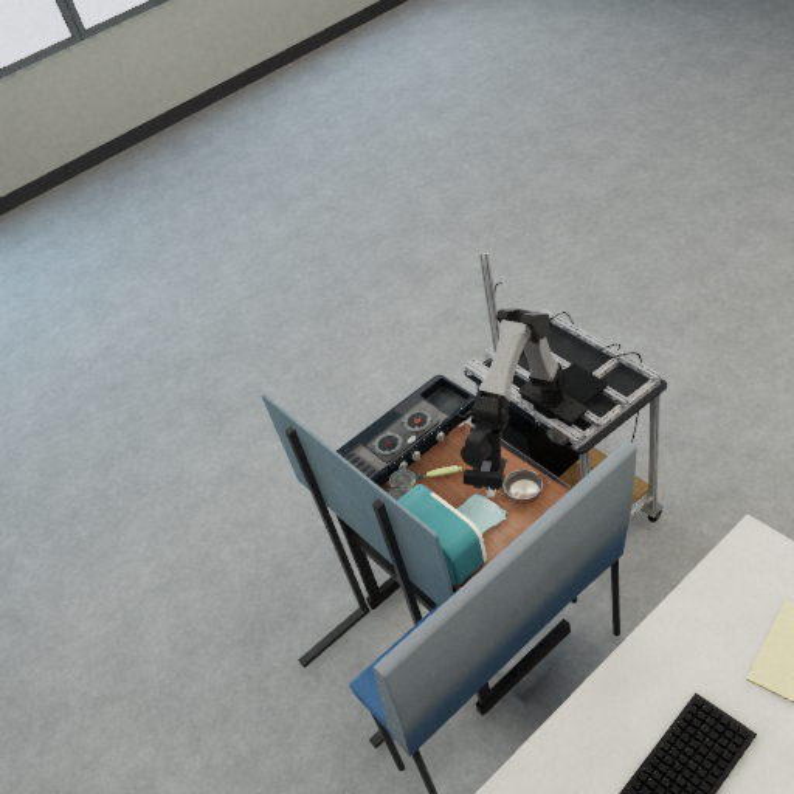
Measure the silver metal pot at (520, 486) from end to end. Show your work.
Real span ~ 9.8 cm
Edge pixels: (504, 486), (542, 486)
Span in pixels = 542 - 504 = 38 px
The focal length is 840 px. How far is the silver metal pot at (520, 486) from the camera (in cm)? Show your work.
Depth = focal length * real span / span in pixels = 840 * 9.8 / 38 = 216.6 cm
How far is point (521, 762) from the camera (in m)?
1.67
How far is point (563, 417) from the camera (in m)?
2.30
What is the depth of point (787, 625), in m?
1.76
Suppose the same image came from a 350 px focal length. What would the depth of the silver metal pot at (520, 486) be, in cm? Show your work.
Depth = focal length * real span / span in pixels = 350 * 9.8 / 38 = 90.3 cm
